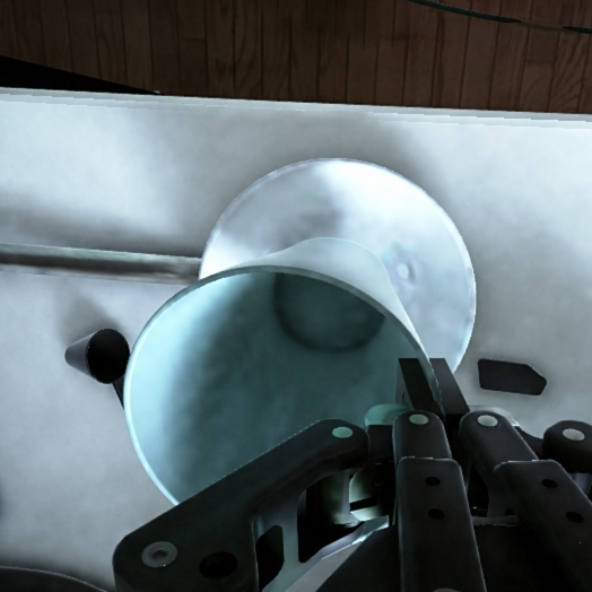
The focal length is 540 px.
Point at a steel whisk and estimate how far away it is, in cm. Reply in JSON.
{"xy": [140, 273], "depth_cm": 29.4}
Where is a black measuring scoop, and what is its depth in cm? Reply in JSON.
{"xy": [93, 354], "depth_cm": 33.2}
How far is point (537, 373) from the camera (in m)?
0.307
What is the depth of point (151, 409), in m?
0.163
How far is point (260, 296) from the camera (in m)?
0.242
